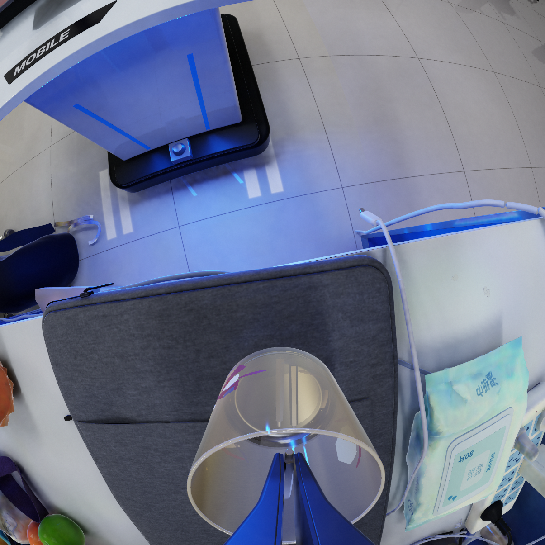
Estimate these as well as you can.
The plug near column 540, row 423 sits 6.2 inches from the camera.
From the lens, pixel column 258, row 171 is about 35.2 inches away.
The distance from the camera to pixel column 489, row 243 is 7.1 inches.
The depth of pixel column 310, row 7 is 32.6 inches.
From where the picture was taken, pixel column 310, row 204 is about 35.6 inches away.
